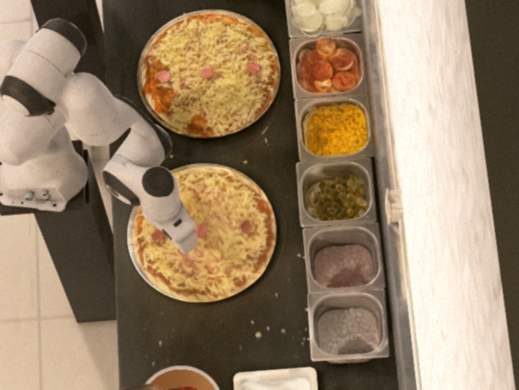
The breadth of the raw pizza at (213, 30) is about 0.3 meters.
